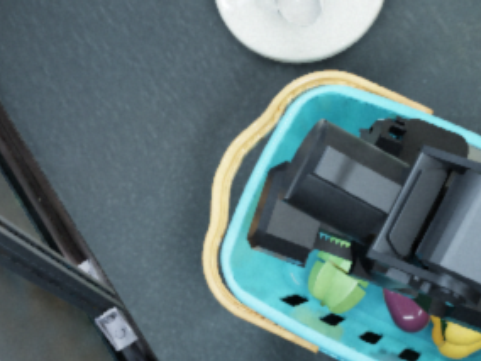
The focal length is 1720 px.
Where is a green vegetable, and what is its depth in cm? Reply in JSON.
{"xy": [329, 283], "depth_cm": 130.9}
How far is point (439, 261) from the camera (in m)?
0.986
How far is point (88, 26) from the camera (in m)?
1.408
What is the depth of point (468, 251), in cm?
98.1
